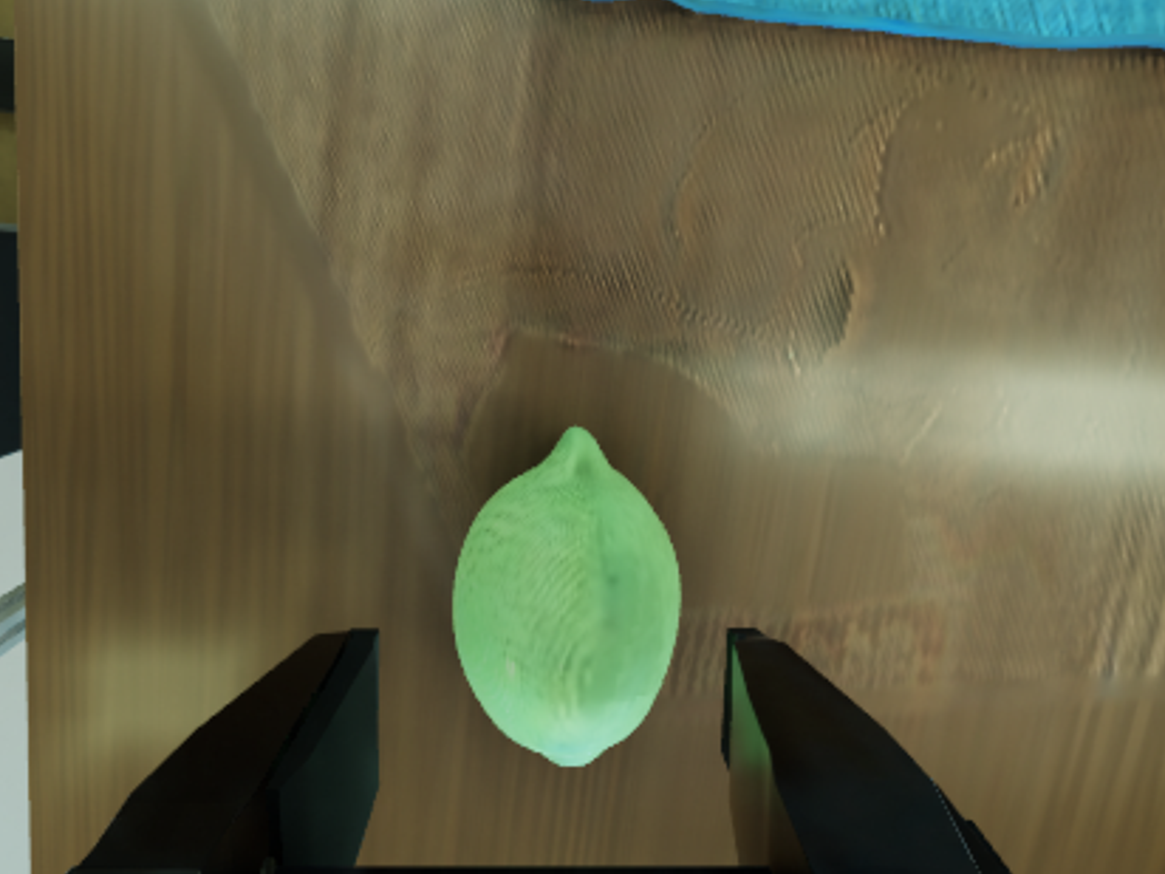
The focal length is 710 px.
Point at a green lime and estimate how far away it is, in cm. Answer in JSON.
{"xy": [544, 637], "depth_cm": 11.8}
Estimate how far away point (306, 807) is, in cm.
7.9
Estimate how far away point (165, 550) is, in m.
0.158
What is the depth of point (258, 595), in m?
0.160
